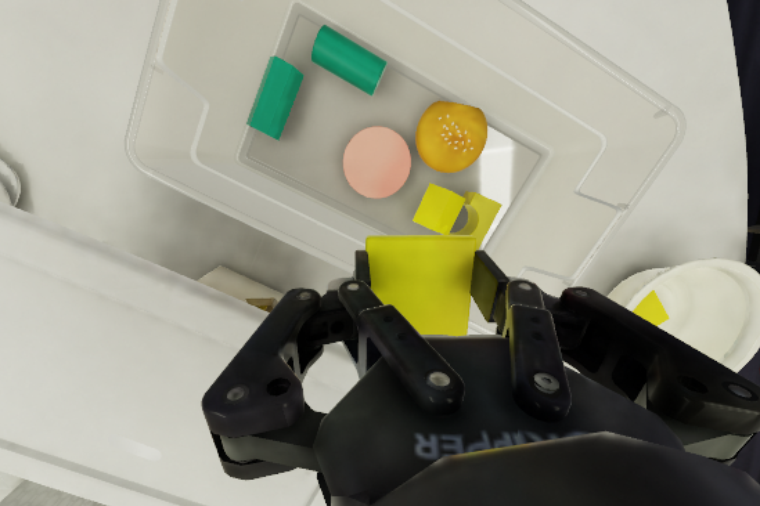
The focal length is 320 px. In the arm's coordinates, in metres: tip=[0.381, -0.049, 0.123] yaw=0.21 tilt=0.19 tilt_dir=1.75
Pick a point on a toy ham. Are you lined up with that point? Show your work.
Toy ham: at (371, 151)
Spot straight below the gripper: (387, 222)
Error right in the image ≈ -0.018 m
Error up in the image ≈ 0.068 m
Image right, in the arm's axes = (cos(yaw), sin(yaw)) = (cos(0.21), sin(0.21)) = (0.978, 0.208)
Image up, in the arm's axes = (-sin(yaw), cos(yaw)) = (-0.208, 0.978)
Move = error right × image right + error up × image up = -0.018 × (0.978, 0.208) + 0.068 × (-0.208, 0.978) = (-0.032, 0.063) m
Target = tip + move = (0.381, -0.049) + (-0.032, 0.063) = (0.349, 0.014) m
Distance to move = √((-0.032)² + 0.063²) = 0.071 m
Lined up (within 0.02 m)? 0.071 ≥ 0.02, so no
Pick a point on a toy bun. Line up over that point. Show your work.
Toy bun: at (445, 129)
Spot straight below the gripper: (387, 222)
Error right in the image ≈ 0.048 m
Error up in the image ≈ 0.087 m
Image right, in the arm's axes = (cos(yaw), sin(yaw)) = (cos(0.21), sin(0.21)) = (0.978, 0.208)
Image up, in the arm's axes = (-sin(yaw), cos(yaw)) = (-0.208, 0.978)
Move = error right × image right + error up × image up = 0.048 × (0.978, 0.208) + 0.087 × (-0.208, 0.978) = (0.029, 0.095) m
Target = tip + move = (0.381, -0.049) + (0.029, 0.095) = (0.410, 0.046) m
Distance to move = √(0.029² + 0.095²) = 0.099 m
Lined up before the move (within 0.02 m)? 0.099 ≥ 0.02, so no
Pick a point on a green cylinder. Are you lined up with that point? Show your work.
Green cylinder: at (367, 72)
Spot straight below the gripper: (387, 222)
Error right in the image ≈ -0.023 m
Error up in the image ≈ 0.130 m
Image right, in the arm's axes = (cos(yaw), sin(yaw)) = (cos(0.21), sin(0.21)) = (0.978, 0.208)
Image up, in the arm's axes = (-sin(yaw), cos(yaw)) = (-0.208, 0.978)
Move = error right × image right + error up × image up = -0.023 × (0.978, 0.208) + 0.130 × (-0.208, 0.978) = (-0.050, 0.122) m
Target = tip + move = (0.381, -0.049) + (-0.050, 0.122) = (0.331, 0.073) m
Distance to move = √((-0.050)² + 0.122²) = 0.132 m
Lined up (within 0.02 m)? 0.132 ≥ 0.02, so no
